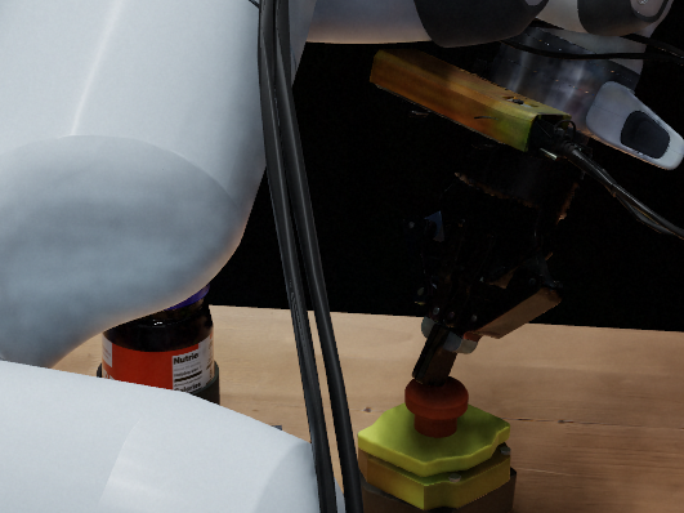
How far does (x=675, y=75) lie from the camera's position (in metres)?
1.854

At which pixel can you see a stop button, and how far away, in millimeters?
[432, 472], 1369 millimeters

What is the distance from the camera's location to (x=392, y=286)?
6.513 feet

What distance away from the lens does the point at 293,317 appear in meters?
0.680

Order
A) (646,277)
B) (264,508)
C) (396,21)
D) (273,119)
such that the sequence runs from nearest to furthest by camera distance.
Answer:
(264,508) < (273,119) < (396,21) < (646,277)

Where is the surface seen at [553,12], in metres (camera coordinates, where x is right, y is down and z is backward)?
(0.121, -0.139, -1.257)

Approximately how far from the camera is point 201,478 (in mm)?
652

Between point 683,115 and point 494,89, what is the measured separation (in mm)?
610

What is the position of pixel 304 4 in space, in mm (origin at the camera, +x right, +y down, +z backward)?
(-13, -90, -788)

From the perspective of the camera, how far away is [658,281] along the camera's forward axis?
1.934 meters

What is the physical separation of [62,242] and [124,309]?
0.048 metres

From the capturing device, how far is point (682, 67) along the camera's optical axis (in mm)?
1851

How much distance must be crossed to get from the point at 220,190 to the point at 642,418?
0.850m

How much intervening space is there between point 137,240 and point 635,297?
125.1cm

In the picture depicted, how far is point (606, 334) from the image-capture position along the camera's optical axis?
1657mm

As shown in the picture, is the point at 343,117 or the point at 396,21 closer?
the point at 396,21

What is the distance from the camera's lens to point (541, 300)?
1336 millimetres

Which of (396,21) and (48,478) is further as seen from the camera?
(396,21)
